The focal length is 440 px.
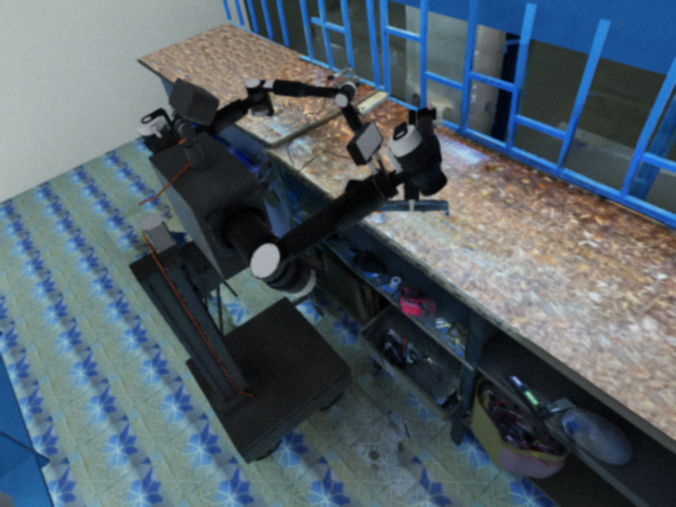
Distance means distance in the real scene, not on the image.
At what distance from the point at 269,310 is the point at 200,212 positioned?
41.92 inches

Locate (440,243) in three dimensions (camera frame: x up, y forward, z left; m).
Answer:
(0.031, 1.363, -0.317)

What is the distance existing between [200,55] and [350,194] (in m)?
2.18

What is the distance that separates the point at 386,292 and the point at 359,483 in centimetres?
85.6

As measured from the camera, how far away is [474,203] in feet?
4.82

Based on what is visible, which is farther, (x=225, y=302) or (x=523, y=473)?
(x=225, y=302)

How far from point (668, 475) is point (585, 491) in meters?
0.37

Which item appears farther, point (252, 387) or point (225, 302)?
point (225, 302)

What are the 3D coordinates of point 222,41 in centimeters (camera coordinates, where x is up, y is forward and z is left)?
(129.6, 270.6, 70.8)

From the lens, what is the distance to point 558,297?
1.18 metres

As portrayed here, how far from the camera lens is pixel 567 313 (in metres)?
1.14

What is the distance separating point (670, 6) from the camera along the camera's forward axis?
99.7 centimetres

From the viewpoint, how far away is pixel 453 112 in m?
2.46

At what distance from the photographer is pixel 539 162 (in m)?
1.53

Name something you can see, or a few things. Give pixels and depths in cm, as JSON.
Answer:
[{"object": "dark remote control", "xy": [439, 205], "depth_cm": 136.4}, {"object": "red multimeter", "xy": [414, 305], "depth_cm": 157.6}]

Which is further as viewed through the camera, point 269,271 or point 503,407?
point 503,407

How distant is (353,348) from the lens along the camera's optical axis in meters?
2.33

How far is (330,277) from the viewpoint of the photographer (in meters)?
2.08
